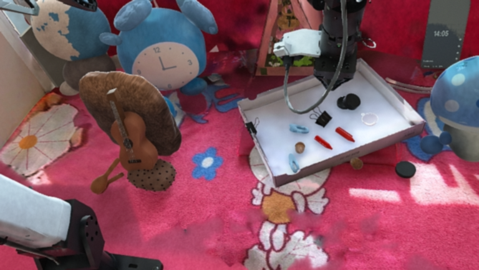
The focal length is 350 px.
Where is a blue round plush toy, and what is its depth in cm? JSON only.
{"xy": [176, 35], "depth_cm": 72.6}
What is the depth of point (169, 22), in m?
0.72
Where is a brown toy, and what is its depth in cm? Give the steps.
Position in the image: (125, 95)
Endpoints: (125, 73), (138, 188)
Apparent size = sqrt((138 - 125)**2 + (188 - 73)**2) = 116 px
Real size ~ 20.8 cm
Distance = focal length * real size / apparent size = 350 * 20.8 / 116 = 62.8 cm
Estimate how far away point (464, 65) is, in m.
0.51
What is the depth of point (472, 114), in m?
0.51
